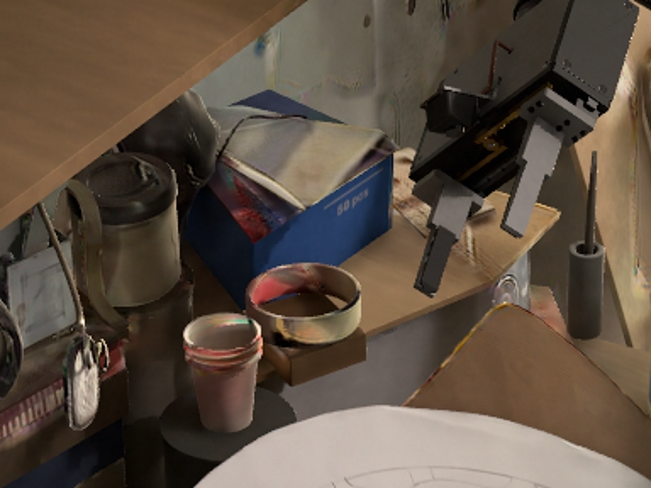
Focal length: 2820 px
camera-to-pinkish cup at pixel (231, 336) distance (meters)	1.78
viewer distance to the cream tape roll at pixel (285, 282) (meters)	1.86
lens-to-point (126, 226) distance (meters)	1.78
